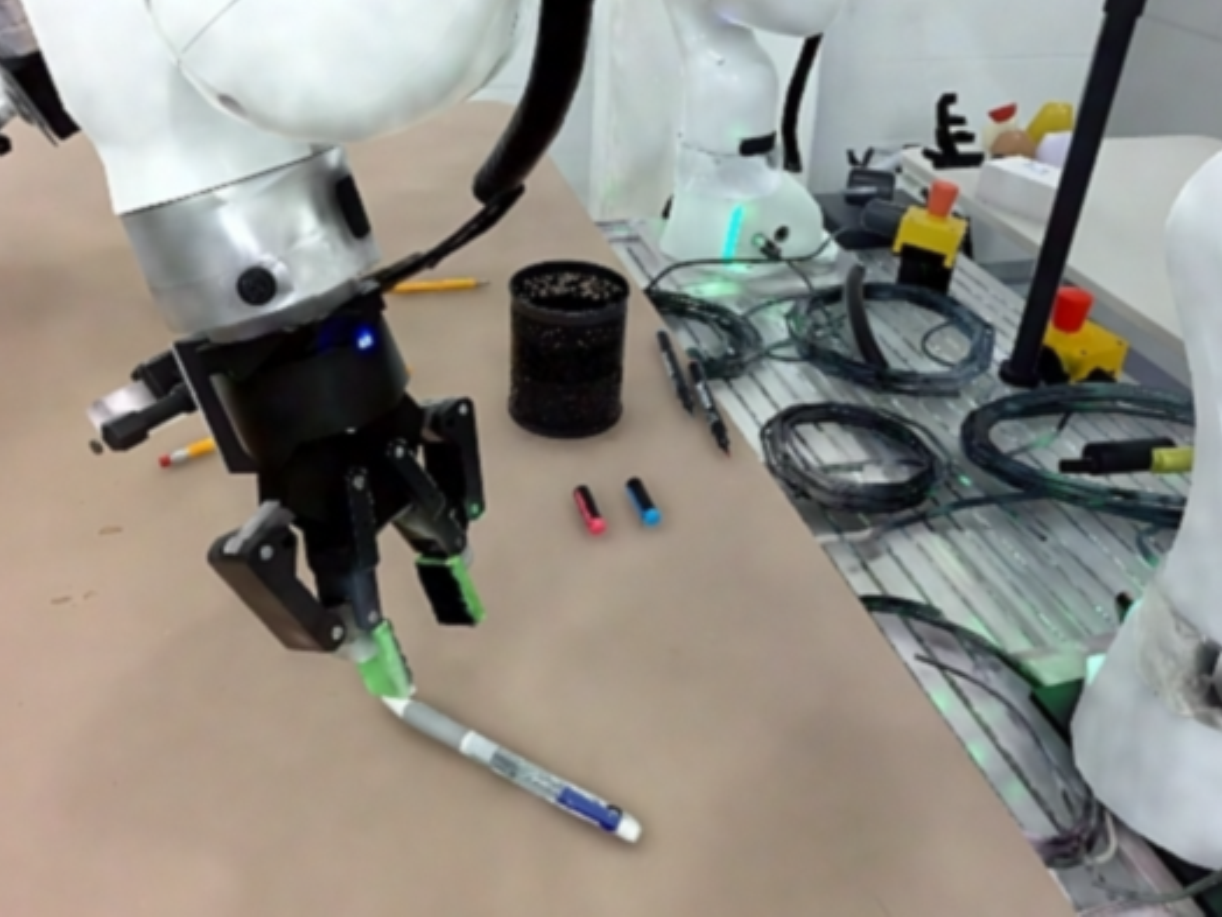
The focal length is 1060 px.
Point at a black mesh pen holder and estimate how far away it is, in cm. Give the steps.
Position in the image: (546, 379)
Edges: (569, 259), (569, 438)
Span in the image = 438 − 259 = 179 px
Real span ≈ 12.8 cm
Distance = focal length × real span ÷ span in the image = 1060 × 12.8 ÷ 179 = 75.8 cm
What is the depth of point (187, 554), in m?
0.608
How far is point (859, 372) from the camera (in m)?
1.082
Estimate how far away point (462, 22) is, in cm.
28.7
